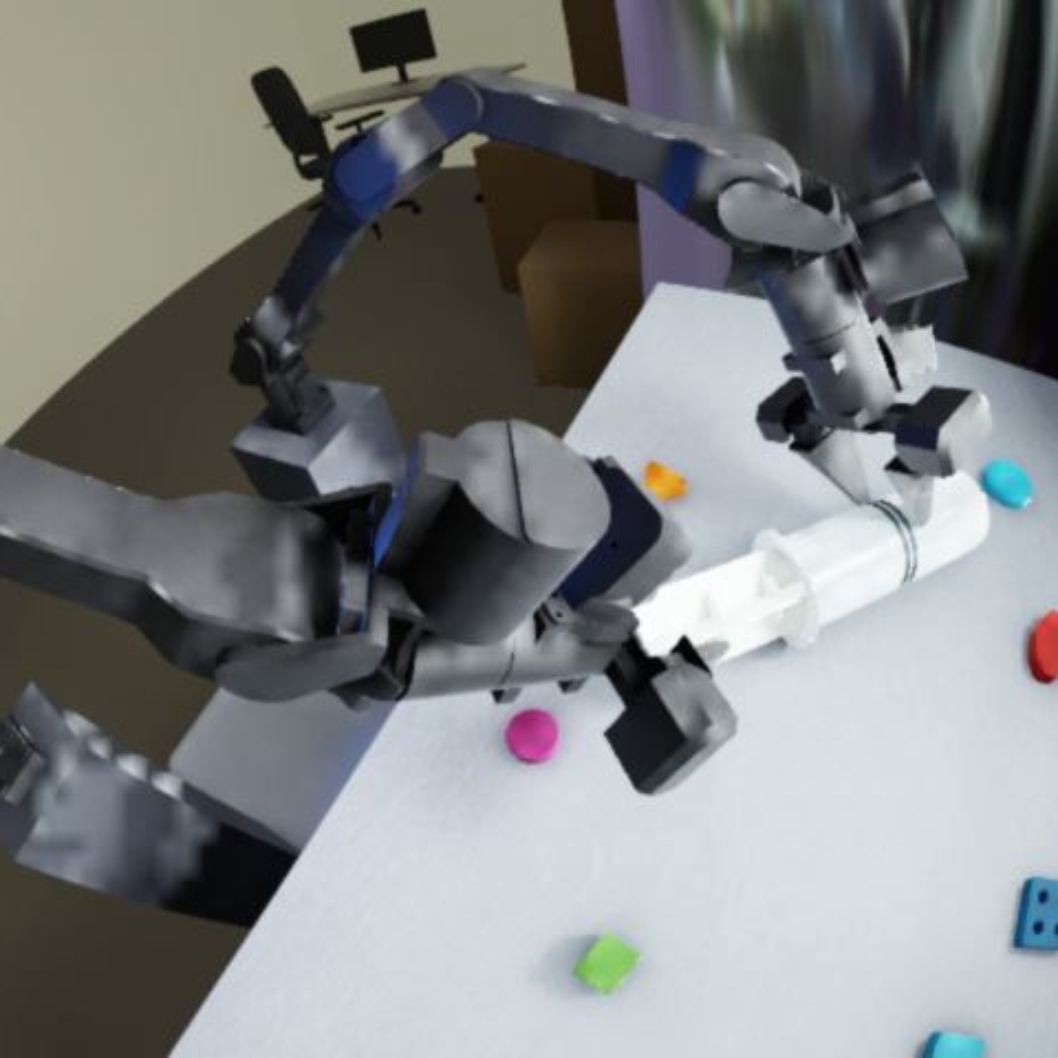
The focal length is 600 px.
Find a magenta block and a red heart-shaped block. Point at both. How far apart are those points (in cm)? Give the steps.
Magenta block: at (525, 735), depth ≈ 37.3 cm
Red heart-shaped block: at (1054, 653), depth ≈ 30.2 cm
Offset across the image ≈ 40.8 cm
Depth offset = 37.3 - 30.2 = 7.1 cm
Straight-line distance = √(offset across the image² + depth offset²) = √(40.8² + 7.1²) = 41.4 cm
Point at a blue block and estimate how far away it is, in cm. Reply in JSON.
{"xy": [1041, 913], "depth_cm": 20.2}
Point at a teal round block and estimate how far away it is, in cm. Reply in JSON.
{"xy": [1015, 494], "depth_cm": 39.9}
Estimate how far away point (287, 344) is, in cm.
54.6
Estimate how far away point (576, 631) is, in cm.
25.8
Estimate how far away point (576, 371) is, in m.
1.761
